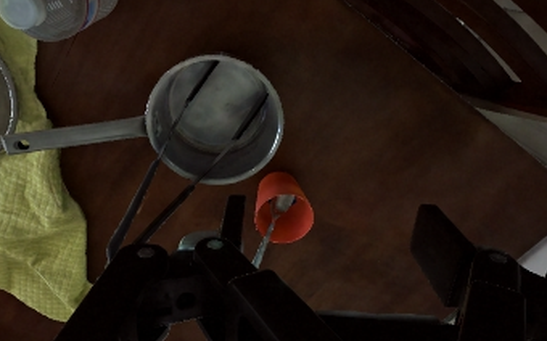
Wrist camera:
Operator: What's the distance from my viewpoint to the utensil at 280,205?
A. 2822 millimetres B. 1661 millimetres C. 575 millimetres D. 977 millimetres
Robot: C. 575 millimetres
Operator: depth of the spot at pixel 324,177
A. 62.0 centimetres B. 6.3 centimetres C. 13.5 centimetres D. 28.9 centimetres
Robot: A. 62.0 centimetres
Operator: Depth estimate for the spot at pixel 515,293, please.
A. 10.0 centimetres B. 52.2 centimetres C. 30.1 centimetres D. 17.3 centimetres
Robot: A. 10.0 centimetres
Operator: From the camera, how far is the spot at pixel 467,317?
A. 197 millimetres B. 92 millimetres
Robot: B. 92 millimetres
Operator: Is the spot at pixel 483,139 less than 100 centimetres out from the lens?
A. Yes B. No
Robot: A. Yes
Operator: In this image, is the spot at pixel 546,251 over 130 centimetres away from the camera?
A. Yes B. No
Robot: B. No
